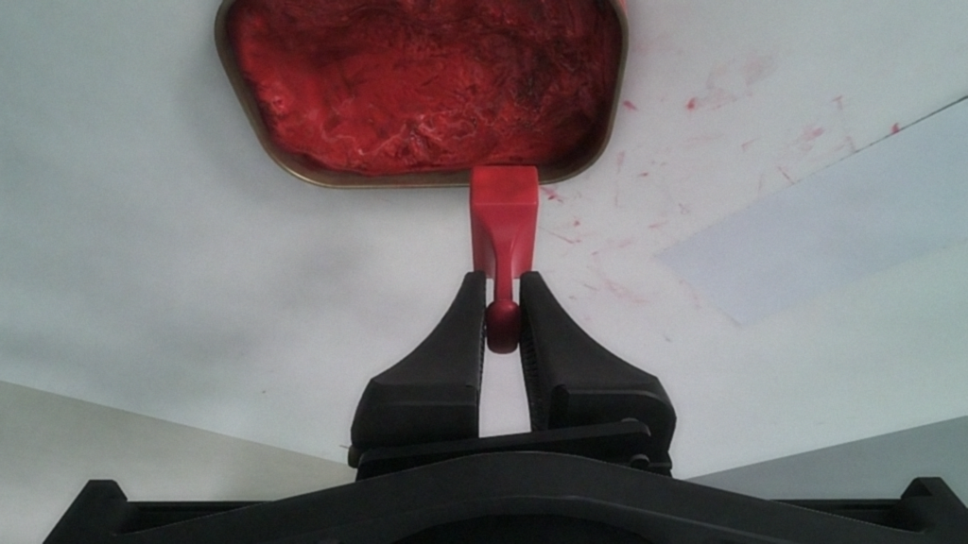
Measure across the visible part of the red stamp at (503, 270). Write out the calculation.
Physical span ≈ 5.9 cm
Edges: (503, 166), (503, 354)
Span in the image = 354 - 166 = 188 px
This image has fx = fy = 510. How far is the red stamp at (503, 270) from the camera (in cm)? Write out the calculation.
Depth = focal length * physical span / span in the image = 510 * 5.9 / 188 = 16.0 cm
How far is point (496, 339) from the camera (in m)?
0.147
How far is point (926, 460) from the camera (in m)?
0.777
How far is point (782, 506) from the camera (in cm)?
8.1
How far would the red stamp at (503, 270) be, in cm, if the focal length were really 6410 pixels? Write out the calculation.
Depth = focal length * physical span / span in the image = 6410 * 5.9 / 188 = 201.2 cm
